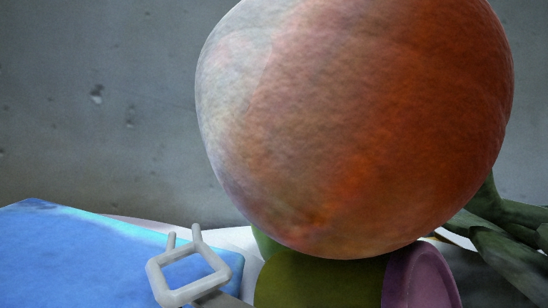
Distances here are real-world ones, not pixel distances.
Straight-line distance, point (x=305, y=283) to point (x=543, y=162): 24 cm.
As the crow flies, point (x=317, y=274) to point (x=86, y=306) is 7 cm.
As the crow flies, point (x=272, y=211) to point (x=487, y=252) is 8 cm.
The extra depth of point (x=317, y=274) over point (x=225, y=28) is 2 cm.
